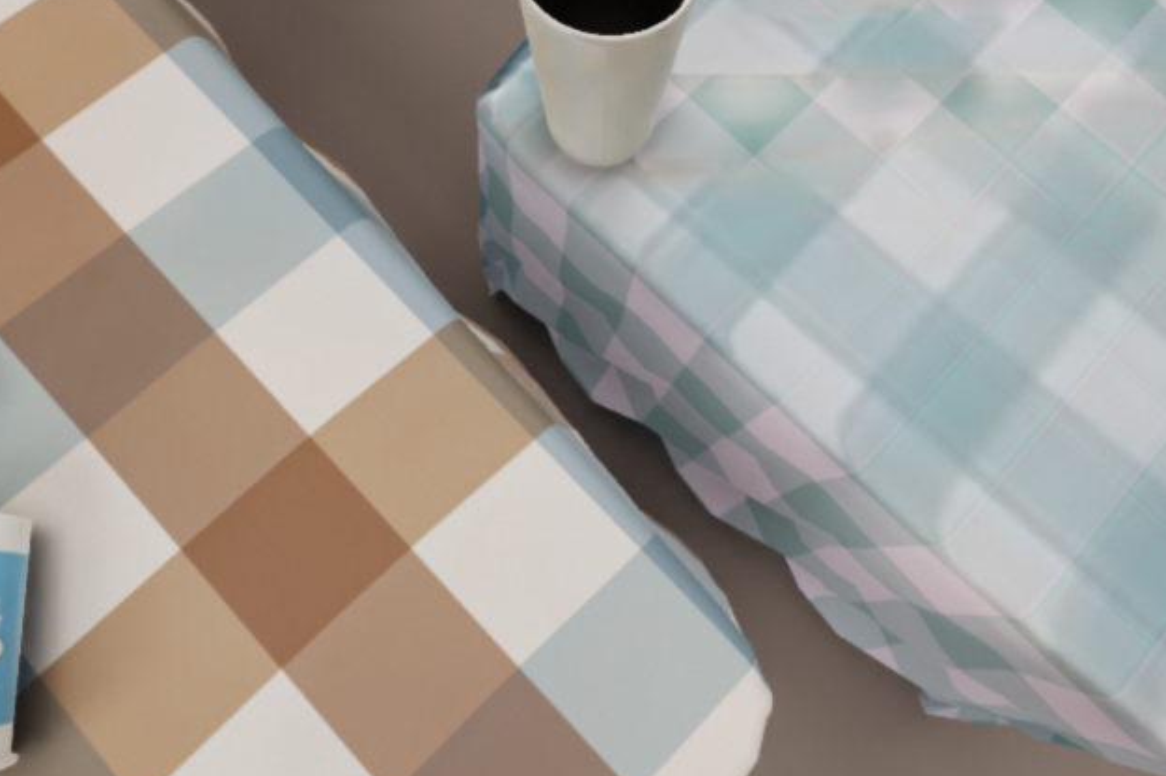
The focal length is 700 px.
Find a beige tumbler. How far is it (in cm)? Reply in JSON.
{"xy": [633, 4], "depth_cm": 36.2}
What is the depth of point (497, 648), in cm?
27.2
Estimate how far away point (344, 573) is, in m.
0.276
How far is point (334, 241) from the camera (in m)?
0.308
